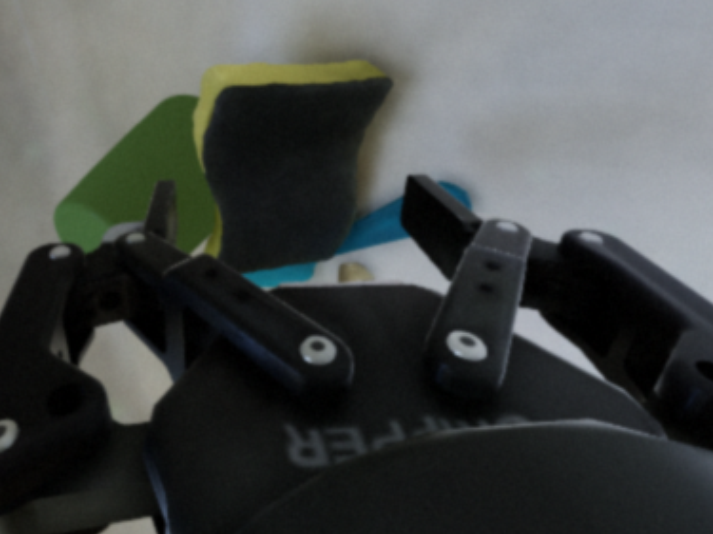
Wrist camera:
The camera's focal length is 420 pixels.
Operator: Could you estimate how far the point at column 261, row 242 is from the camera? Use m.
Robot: 0.207m
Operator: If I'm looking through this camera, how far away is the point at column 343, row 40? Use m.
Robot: 0.167m
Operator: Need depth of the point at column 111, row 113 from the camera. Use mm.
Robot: 231mm
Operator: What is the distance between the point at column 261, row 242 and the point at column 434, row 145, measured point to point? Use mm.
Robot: 90mm
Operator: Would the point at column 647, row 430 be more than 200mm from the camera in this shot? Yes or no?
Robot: no
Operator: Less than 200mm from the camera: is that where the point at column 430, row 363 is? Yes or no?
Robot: yes
